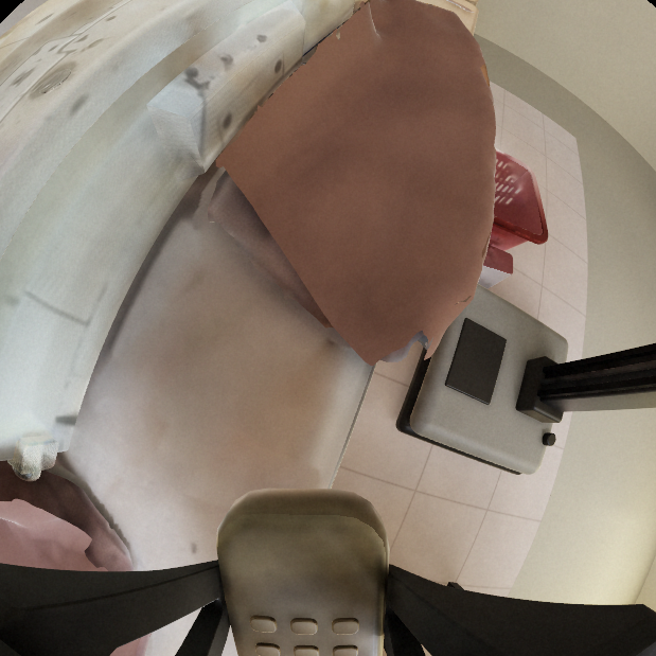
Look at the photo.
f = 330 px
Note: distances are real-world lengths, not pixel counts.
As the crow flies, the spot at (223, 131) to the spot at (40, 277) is 4.5 in.
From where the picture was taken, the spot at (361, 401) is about 5.9 in away.
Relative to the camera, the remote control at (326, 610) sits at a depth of 2.3 in.
